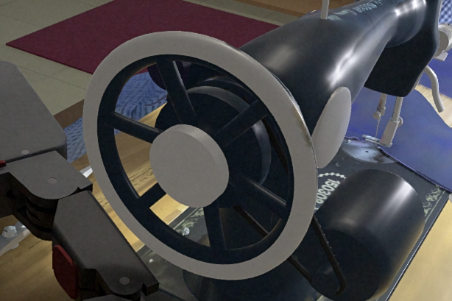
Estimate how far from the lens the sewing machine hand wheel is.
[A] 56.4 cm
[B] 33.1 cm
B
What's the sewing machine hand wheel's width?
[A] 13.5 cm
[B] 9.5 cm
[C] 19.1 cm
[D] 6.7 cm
A
